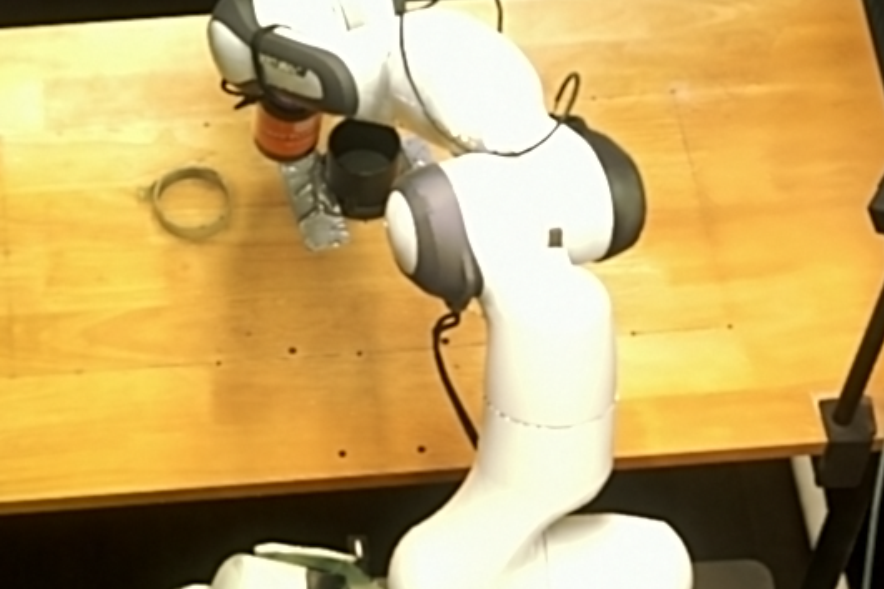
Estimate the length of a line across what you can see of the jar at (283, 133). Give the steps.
True size ≈ 6.9 cm
Edges: (251, 127), (317, 140)
Apparent size = √((317 − 251)² + (140 − 127)²) = 67 px
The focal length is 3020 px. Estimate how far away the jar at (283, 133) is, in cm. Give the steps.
Distance from the camera = focal length × true size ÷ apparent size = 3020 × 6.9 ÷ 67 = 311.0 cm
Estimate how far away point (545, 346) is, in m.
2.400
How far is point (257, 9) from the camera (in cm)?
274.2
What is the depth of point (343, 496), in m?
4.008
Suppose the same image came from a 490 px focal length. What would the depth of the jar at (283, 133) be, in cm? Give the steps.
Distance from the camera = focal length × true size ÷ apparent size = 490 × 6.9 ÷ 67 = 50.5 cm
